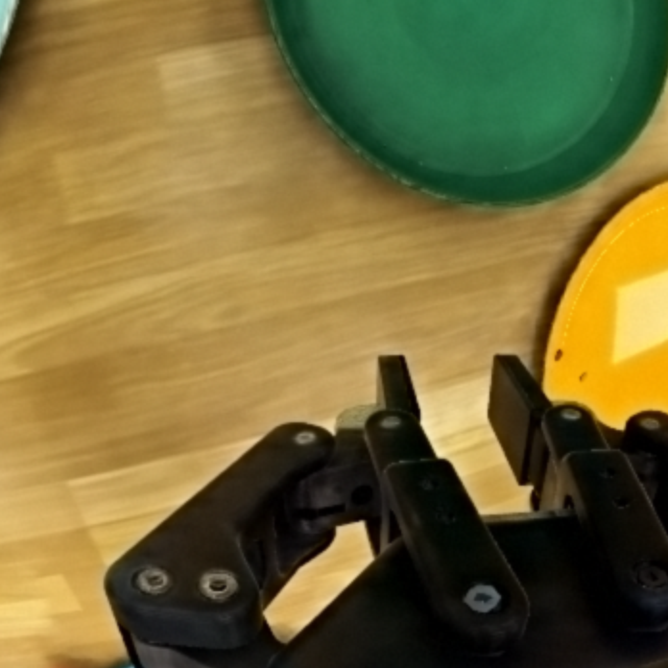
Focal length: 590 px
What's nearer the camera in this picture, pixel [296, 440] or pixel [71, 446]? pixel [296, 440]
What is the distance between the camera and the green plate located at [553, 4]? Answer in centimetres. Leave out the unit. 21.5
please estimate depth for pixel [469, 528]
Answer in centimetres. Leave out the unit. 8.4
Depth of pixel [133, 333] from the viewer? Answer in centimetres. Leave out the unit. 22.7
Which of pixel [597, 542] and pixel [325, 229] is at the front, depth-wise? pixel [597, 542]
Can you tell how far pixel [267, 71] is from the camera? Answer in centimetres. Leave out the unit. 20.4
